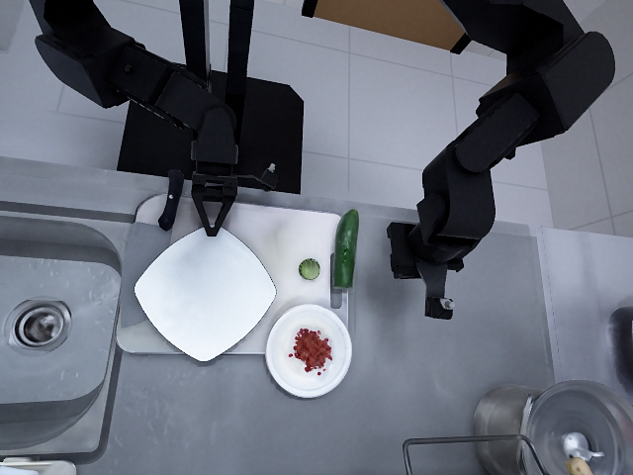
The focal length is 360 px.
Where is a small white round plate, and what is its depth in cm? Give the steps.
Pixel: (285, 369)
Opposite edges: (308, 304), (308, 397)
Size in the image = 397 - 304 = 93 px
Actual size ≈ 15.0 cm
Depth = focal length · actual size / size in the image = 360 · 15.0 / 93 = 58.1 cm
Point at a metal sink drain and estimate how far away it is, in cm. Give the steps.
Pixel: (30, 331)
Opposite edges: (40, 302), (40, 347)
Size in the image = 347 - 302 = 45 px
Actual size ≈ 8.7 cm
Depth = focal length · actual size / size in the image = 360 · 8.7 / 45 = 69.6 cm
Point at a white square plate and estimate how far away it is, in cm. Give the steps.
Pixel: (189, 309)
Opposite edges: (162, 335), (249, 248)
Size in the image = √((249 - 162)² + (335 - 248)²) = 123 px
Actual size ≈ 18.9 cm
Depth = focal length · actual size / size in the image = 360 · 18.9 / 123 = 55.3 cm
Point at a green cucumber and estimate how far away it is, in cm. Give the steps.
Pixel: (346, 223)
Opposite edges: (342, 288), (348, 210)
Size in the image = √((348 - 342)² + (288 - 210)²) = 78 px
Actual size ≈ 15.0 cm
Depth = focal length · actual size / size in the image = 360 · 15.0 / 78 = 69.2 cm
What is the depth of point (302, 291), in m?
0.66
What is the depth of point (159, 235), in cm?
62.0
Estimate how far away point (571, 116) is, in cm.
45.8
